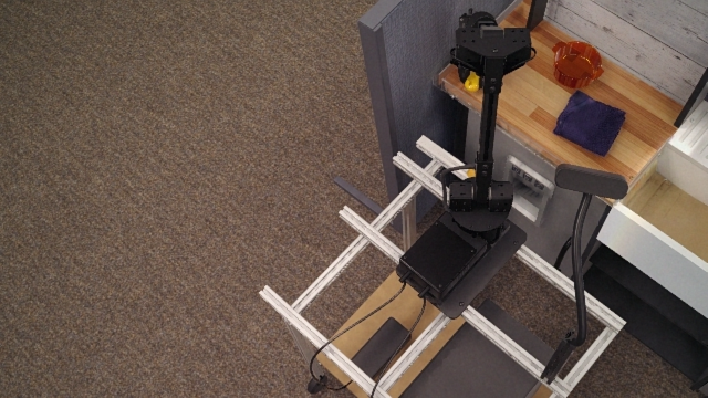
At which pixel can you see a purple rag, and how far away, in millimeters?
(591, 132), 1414 millimeters

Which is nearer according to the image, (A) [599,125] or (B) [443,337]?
(A) [599,125]

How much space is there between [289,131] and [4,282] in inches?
31.98

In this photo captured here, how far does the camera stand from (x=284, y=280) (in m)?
1.912

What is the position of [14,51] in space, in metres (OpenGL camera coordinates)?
(-0.986, 0.429, -2.285)

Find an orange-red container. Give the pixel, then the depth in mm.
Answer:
(575, 69), 1488 mm

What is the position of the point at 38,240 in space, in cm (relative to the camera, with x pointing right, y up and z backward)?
(-80.8, -10.6, -201.0)

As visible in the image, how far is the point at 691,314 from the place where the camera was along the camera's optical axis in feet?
5.255

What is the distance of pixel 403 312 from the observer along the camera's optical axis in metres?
1.677

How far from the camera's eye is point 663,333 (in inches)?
69.19

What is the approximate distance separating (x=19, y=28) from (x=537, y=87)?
5.266 ft

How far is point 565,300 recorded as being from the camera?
1838mm

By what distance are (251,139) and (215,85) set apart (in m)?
0.211

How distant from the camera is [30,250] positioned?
1.999 meters

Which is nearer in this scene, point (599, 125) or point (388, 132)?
point (599, 125)

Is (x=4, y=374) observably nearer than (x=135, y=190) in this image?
Yes

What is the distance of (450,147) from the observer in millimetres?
1833

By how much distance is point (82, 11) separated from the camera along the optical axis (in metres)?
2.332

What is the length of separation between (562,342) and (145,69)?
1560 mm
